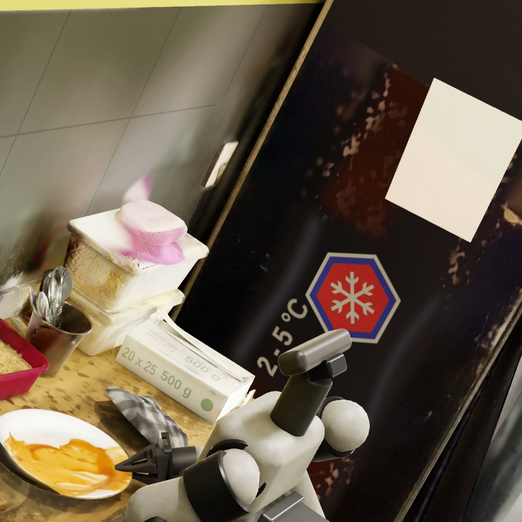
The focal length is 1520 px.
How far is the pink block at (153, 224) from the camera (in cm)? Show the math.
Actual size ≈ 13.9 cm
Endpoints: (123, 204), (178, 240)
Apparent size = sqrt((178 - 123)^2 + (240 - 204)^2) = 66 px
Depth = focal length * actual size / apparent size = 1520 * 13.9 / 66 = 320.1 cm
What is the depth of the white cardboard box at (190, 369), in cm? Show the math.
Actual size ≈ 27.9 cm
Endpoints: (131, 330), (241, 402)
Apparent size = sqrt((241 - 131)^2 + (402 - 330)^2) = 131 px
Depth = focal length * actual size / apparent size = 1520 * 27.9 / 131 = 323.7 cm
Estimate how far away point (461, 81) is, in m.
3.395
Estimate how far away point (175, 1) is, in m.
3.009
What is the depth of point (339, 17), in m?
3.501
